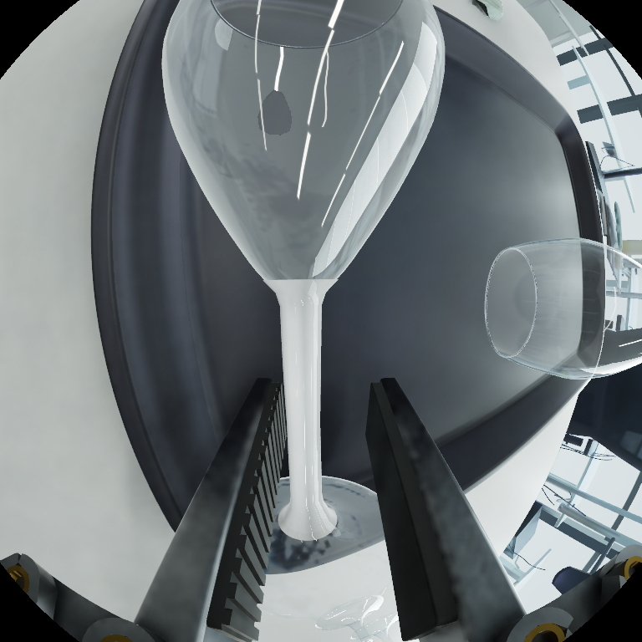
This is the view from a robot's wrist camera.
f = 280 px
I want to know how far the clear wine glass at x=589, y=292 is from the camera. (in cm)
7.7 cm

